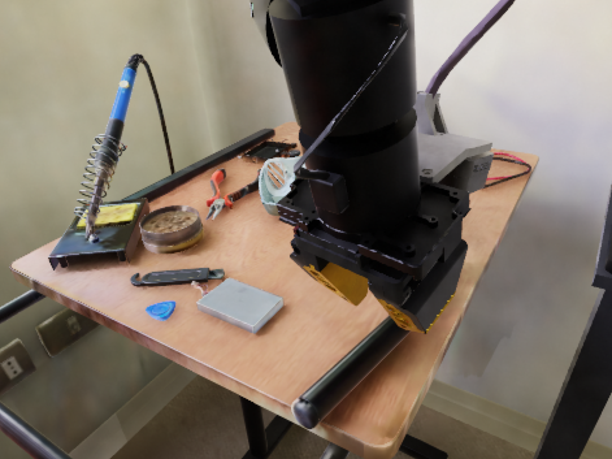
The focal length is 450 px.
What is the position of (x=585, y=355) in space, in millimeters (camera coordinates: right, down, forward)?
(310, 142, 494)

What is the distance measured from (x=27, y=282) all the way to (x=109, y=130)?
171 mm

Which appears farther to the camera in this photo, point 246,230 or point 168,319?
point 246,230

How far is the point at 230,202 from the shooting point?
52.1 cm

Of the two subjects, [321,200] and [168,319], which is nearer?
[321,200]

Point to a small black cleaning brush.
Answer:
(182,280)

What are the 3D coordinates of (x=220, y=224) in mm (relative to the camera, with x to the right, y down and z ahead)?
(-97, -4, 494)

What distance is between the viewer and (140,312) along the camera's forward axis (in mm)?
367

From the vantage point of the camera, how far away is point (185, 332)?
344 millimetres

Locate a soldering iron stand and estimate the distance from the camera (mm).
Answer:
[102, 238], 444 mm

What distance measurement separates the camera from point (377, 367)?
0.997 ft

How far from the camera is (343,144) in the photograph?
0.207m

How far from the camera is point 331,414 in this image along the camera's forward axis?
27.2 centimetres

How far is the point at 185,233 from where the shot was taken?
44.0 cm

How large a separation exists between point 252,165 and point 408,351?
0.399 meters

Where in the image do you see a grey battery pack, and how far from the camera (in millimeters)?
(216, 303), 359 millimeters

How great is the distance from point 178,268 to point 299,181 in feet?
0.651

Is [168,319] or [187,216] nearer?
[168,319]

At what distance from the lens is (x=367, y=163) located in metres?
0.199

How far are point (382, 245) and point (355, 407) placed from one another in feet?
0.387
